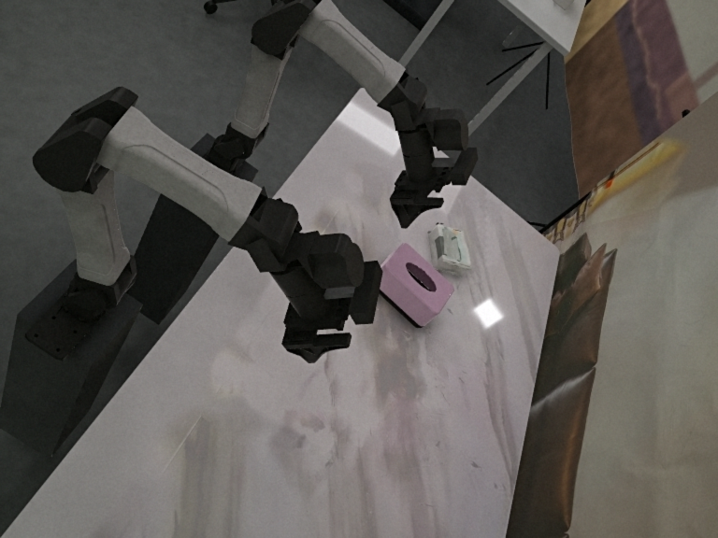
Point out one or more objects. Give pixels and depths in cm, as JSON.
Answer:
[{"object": "pink tissue box", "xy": [397, 276], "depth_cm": 132.9}]

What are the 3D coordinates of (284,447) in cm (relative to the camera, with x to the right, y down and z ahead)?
(-13.2, 31.8, 109.4)

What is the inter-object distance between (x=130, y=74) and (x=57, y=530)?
6.203ft

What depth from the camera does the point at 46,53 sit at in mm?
2189

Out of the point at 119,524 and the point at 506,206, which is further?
the point at 506,206

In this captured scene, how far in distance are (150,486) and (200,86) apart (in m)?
1.895

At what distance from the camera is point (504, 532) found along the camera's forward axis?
123.3 centimetres

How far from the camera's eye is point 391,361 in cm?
130.7

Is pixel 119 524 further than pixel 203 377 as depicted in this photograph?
No

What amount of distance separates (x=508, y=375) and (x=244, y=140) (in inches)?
31.80

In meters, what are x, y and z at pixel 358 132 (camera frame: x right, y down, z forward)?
(-0.001, -0.365, 1.638)

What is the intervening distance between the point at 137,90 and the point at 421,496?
6.061ft

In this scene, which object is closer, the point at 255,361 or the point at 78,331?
the point at 78,331

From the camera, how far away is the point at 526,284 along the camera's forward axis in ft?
5.472

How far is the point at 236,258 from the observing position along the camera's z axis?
124.5 cm

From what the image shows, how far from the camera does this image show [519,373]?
4.863ft

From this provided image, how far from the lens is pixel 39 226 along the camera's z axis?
6.098 ft

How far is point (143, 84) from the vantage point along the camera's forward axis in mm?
2339
